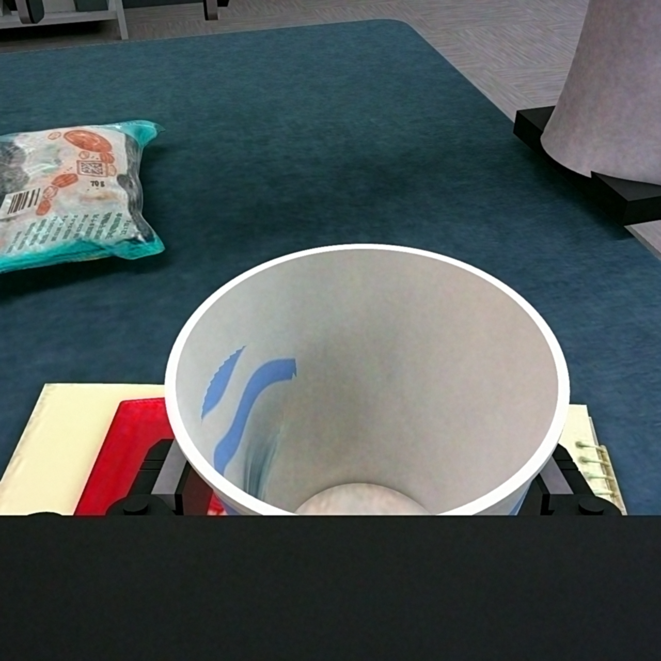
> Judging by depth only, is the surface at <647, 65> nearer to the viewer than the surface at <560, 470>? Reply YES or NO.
NO
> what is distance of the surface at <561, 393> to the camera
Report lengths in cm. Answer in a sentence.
In this image, the depth of the surface at <561, 393> is roughly 14.0 centimetres.
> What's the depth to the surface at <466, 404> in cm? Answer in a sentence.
Seen from the camera, the surface at <466, 404> lies at a depth of 19.4 centimetres.
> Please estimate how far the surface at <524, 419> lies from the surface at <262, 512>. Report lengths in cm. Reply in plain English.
Straight-line distance, the surface at <524, 419> to the surface at <262, 512>: 7.2 centimetres.
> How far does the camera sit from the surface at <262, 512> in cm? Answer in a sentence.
The surface at <262, 512> is at a depth of 12.2 centimetres.
